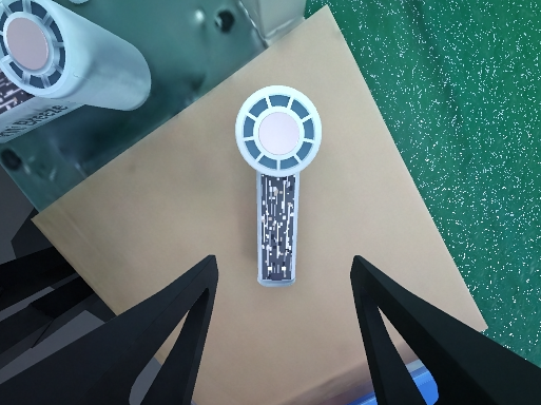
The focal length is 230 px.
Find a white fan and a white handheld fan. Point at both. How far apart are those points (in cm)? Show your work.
White fan: at (79, 65), depth ≈ 12.9 cm
White handheld fan: at (277, 157), depth ≈ 14.0 cm
Gap across the image ≈ 12.2 cm
Depth gap = 14.0 − 12.9 = 1.1 cm
Distance = √(gap across the image² + depth gap²) = √(12.2² + 1.1²) = 12.2 cm
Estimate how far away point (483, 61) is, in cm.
21.3
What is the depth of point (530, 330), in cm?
27.3
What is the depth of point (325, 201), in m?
0.212
